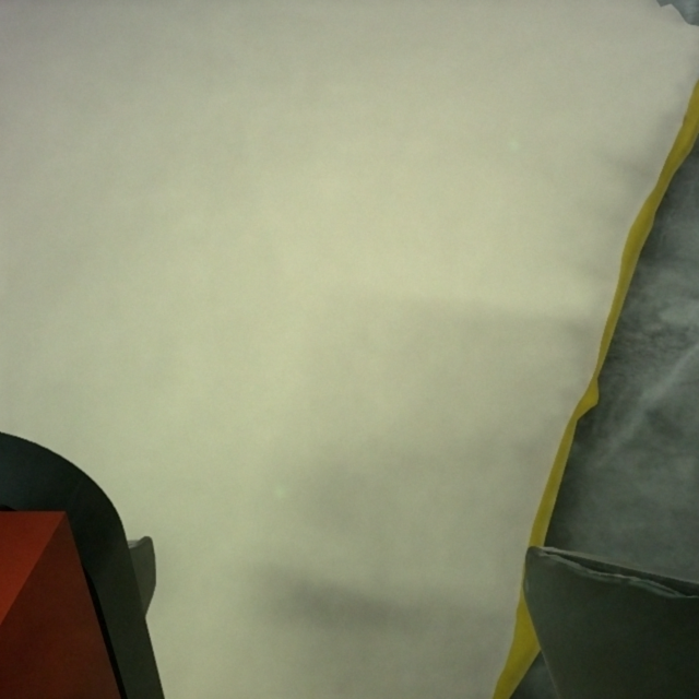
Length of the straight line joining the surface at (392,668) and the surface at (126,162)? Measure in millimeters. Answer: Straight line: 206 mm.
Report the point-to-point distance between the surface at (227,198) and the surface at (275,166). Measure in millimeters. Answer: Looks like 22 mm.
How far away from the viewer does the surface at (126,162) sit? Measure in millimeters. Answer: The depth is 237 mm.
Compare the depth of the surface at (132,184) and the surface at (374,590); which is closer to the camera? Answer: Should be the surface at (374,590).
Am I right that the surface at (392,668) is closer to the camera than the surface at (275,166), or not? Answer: yes
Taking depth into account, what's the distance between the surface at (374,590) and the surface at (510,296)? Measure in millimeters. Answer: Around 111 mm.
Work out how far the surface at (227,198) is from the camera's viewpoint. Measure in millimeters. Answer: 225 mm or so.
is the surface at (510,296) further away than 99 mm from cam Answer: yes
